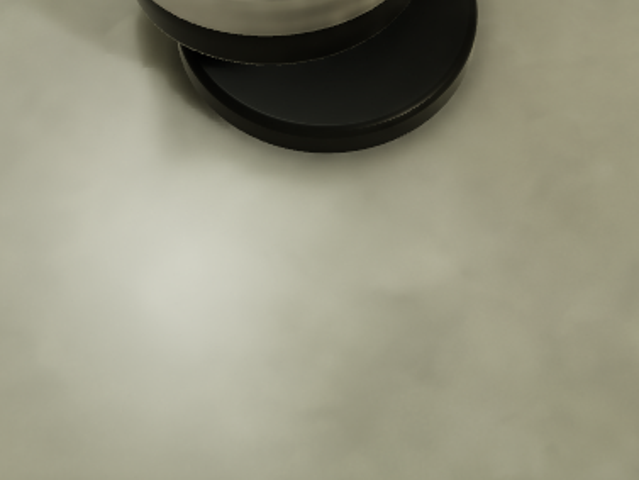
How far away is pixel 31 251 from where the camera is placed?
2.419ft

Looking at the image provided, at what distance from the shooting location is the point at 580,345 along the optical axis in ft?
2.348

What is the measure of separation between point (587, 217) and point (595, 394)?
95 mm

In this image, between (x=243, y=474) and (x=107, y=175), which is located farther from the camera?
(x=107, y=175)

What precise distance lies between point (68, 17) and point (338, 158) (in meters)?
0.170

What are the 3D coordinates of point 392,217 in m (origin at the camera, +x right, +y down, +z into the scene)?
(0.037, -0.011, 0.747)

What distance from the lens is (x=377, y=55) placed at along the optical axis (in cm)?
76.4

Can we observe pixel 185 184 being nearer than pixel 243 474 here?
No

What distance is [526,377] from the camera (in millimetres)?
708

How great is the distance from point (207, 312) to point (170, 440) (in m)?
0.067

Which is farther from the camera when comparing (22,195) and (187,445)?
(22,195)

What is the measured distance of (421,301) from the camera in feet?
2.382

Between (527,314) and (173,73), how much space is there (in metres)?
0.227

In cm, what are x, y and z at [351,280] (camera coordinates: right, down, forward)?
(1.6, 2.0, 73.1)

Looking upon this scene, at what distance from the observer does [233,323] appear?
720 mm

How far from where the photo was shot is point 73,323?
0.720 m

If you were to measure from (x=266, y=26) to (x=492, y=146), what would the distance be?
0.459 ft

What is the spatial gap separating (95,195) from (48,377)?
3.93 inches

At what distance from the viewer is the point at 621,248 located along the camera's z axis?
0.739m

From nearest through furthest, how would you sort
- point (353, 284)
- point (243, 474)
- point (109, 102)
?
1. point (243, 474)
2. point (353, 284)
3. point (109, 102)

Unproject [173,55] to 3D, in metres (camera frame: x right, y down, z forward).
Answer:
(-0.078, -0.099, 0.790)

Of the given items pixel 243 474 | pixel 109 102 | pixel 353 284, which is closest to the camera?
pixel 243 474

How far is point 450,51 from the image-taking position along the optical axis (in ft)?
2.510
